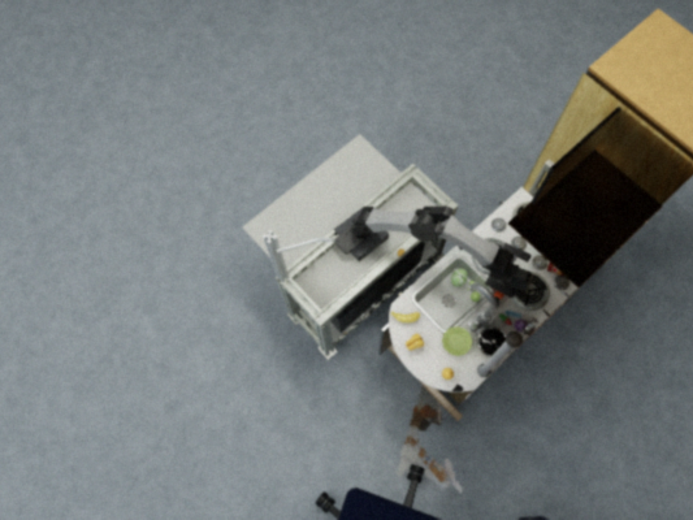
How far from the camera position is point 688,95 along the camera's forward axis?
163.1cm

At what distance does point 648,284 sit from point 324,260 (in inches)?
58.50

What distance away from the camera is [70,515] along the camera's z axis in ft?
7.992

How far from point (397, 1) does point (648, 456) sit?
247.9 cm

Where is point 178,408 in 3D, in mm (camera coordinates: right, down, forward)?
(-682, 606, 2572)

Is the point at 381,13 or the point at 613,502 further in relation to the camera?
the point at 381,13

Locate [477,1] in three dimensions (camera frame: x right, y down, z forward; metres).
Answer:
(0.692, -1.359, 3.295)

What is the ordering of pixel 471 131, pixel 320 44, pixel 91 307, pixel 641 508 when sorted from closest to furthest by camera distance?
pixel 641 508 → pixel 91 307 → pixel 471 131 → pixel 320 44

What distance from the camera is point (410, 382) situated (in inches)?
102.00

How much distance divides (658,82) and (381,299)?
1.276 m

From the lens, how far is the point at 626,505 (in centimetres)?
240.7

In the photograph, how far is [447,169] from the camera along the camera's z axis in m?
2.943

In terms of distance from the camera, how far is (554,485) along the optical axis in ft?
7.997

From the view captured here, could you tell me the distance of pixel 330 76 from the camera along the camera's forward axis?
123.73 inches

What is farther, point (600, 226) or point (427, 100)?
point (427, 100)

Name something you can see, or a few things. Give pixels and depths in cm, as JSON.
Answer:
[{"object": "green plate", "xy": [463, 342], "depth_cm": 207.3}, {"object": "dark brown panel", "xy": [568, 159], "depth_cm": 161.6}]

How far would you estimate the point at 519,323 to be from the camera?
205.3 centimetres

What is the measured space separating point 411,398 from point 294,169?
1181 millimetres
